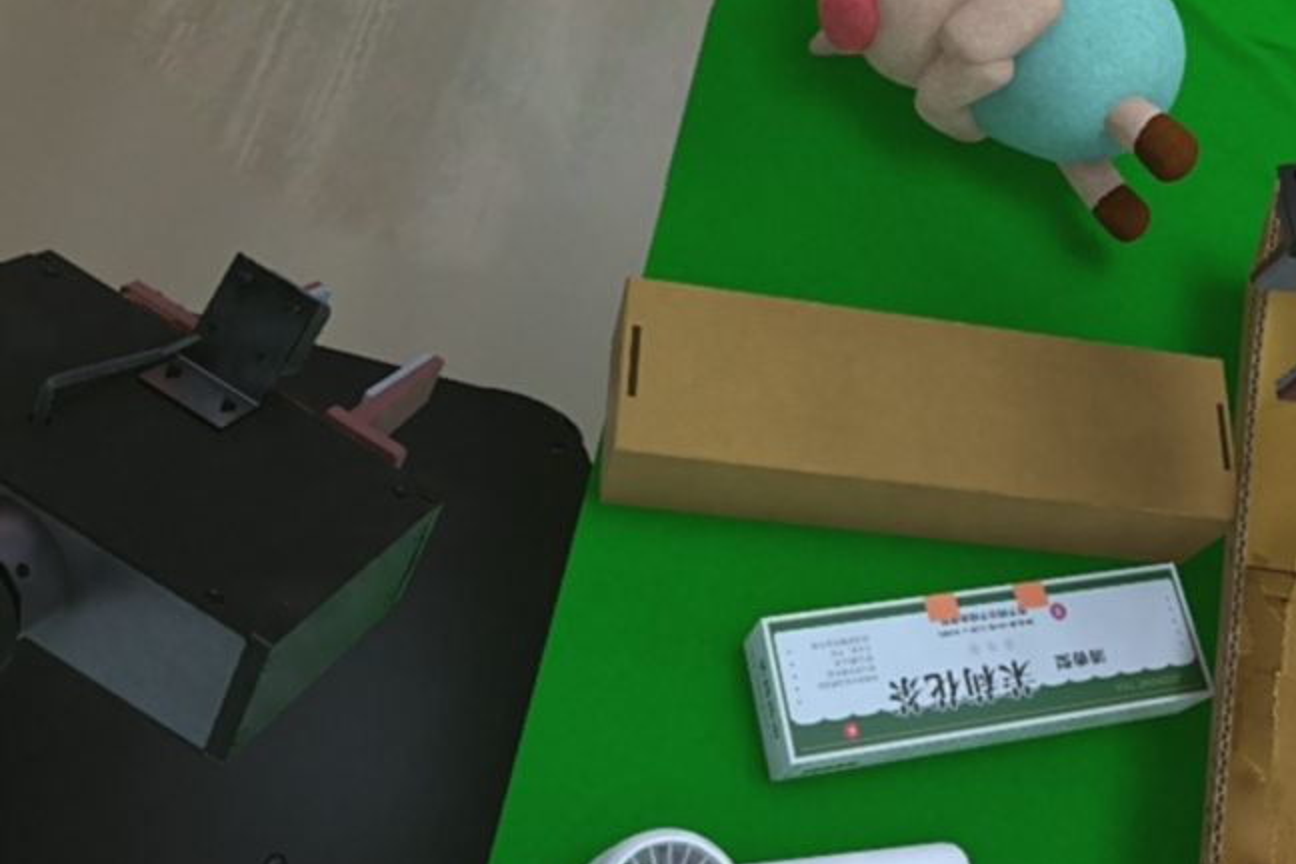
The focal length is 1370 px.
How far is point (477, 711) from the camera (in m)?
0.95
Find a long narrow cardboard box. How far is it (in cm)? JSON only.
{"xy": [963, 427], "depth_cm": 56.5}
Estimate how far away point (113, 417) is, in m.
0.36
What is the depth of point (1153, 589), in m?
0.58
